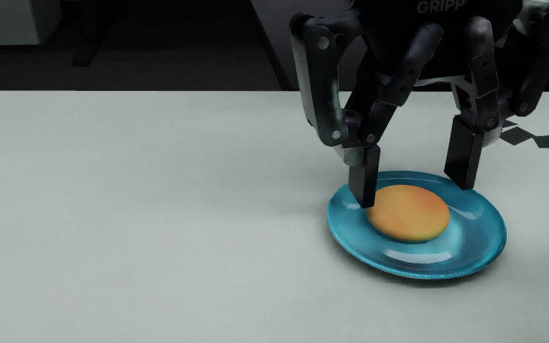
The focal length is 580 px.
Estimate the distance between the camera and the point at [331, 328]. Measure in cm.
26.7 cm
Between the point at [345, 229] and the point at [311, 93], how far is it (cm)?
9.4 cm
the point at [539, 132] vs the point at [345, 229], which is further away
the point at [539, 132]
Camera-to-point at [311, 93] range (cm)?
26.3 cm
Compute the depth of the point at [4, 293] in camera coordinates. Measure in cm.
28.6 cm
